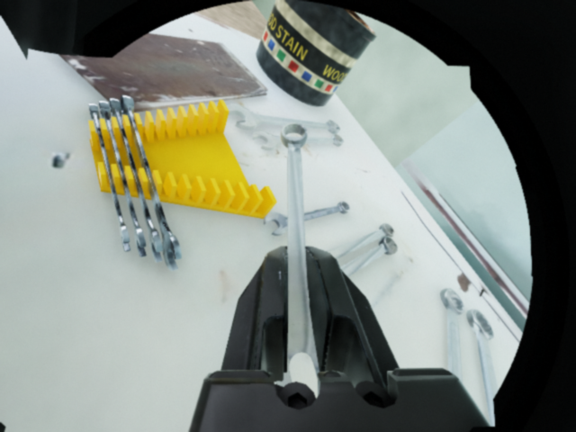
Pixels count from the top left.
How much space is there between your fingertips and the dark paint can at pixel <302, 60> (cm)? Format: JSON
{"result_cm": 31}
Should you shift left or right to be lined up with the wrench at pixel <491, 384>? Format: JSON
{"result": "right"}
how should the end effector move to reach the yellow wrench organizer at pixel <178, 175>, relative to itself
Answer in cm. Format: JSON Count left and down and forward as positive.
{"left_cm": 8, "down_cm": -2, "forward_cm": 6}
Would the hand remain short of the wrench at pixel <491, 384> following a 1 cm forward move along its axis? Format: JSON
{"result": true}
